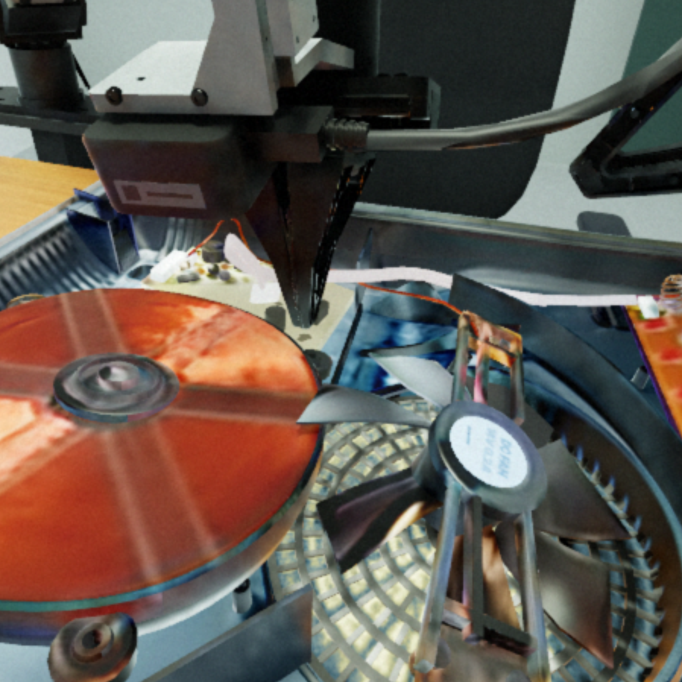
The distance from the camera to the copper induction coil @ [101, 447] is 16 centimetres.
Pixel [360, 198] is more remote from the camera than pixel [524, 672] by 76 centimetres.
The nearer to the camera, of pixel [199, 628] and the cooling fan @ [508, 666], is the cooling fan @ [508, 666].
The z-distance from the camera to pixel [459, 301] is 26 centimetres.
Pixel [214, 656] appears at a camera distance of 13 centimetres.
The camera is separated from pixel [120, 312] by 23 centimetres.
